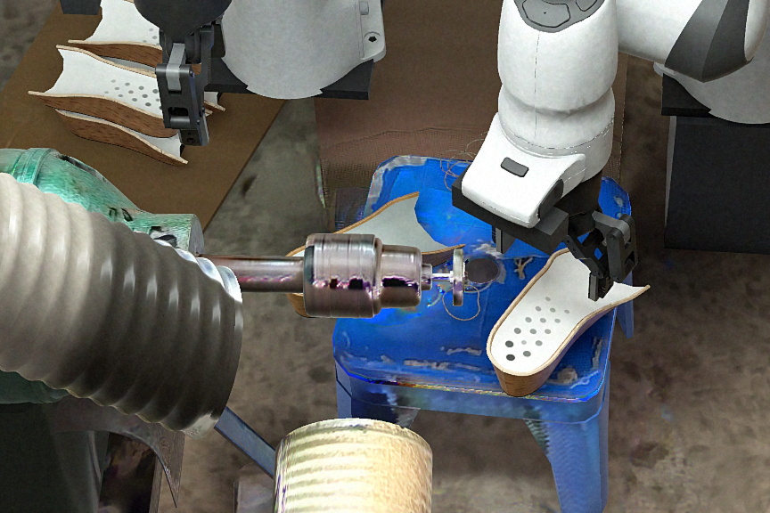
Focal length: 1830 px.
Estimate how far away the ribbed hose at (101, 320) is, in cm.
107.5
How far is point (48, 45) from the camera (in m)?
2.156
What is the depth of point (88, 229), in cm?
105.5
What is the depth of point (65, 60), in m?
2.043
